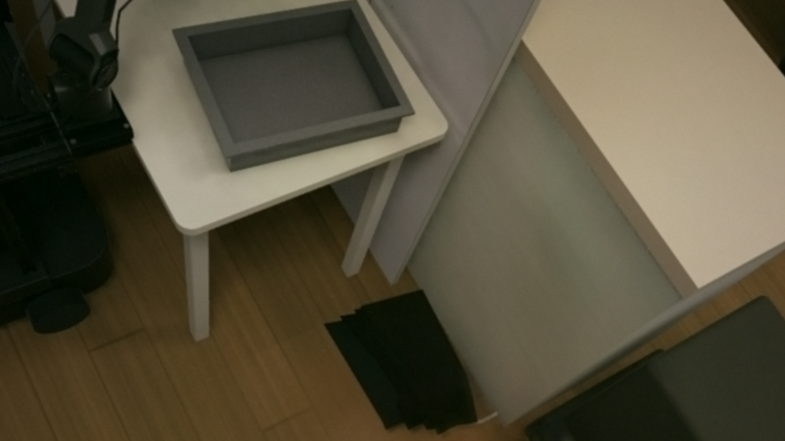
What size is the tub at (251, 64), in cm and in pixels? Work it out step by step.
Physical span: about 38.4 cm
Edge pixels: (199, 101), (386, 56)
Span in pixels = sqrt((386 - 199)^2 + (101 - 56)^2) = 192 px
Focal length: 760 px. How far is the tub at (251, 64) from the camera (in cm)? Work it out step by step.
Depth = focal length * physical span / span in pixels = 760 * 38.4 / 192 = 152.0 cm
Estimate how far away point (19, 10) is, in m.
2.32
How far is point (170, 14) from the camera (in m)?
1.53
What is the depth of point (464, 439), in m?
2.12
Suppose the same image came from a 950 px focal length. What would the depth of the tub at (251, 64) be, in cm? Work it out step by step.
Depth = focal length * physical span / span in pixels = 950 * 38.4 / 192 = 190.0 cm
